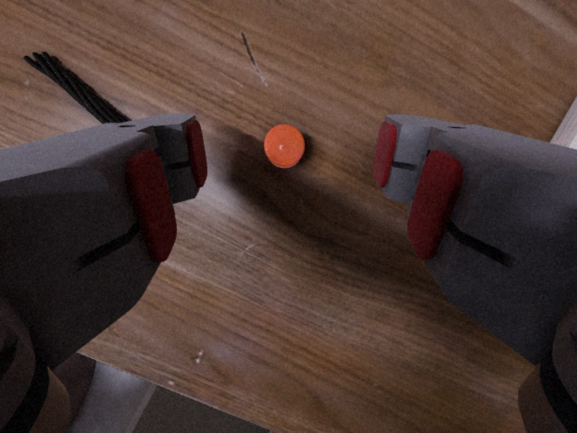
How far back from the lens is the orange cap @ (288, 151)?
approximately 15.4 cm
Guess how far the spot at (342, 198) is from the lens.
approximately 18.5 cm
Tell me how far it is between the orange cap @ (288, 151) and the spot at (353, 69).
approximately 7.9 cm
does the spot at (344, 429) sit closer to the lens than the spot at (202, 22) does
no
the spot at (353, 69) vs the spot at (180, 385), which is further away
the spot at (180, 385)
